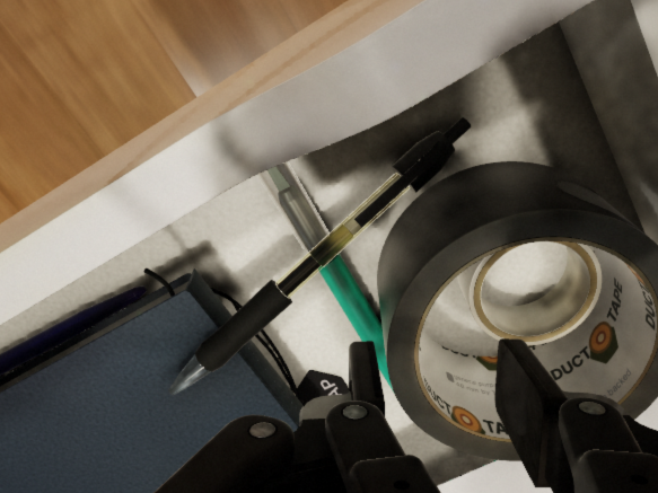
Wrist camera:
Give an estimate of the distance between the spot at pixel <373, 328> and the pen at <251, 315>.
54 millimeters

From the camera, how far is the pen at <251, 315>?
210 millimeters

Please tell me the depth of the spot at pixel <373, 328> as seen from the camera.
238 millimeters

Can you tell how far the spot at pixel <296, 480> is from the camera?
112 millimeters

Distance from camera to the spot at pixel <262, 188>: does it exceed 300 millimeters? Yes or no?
No

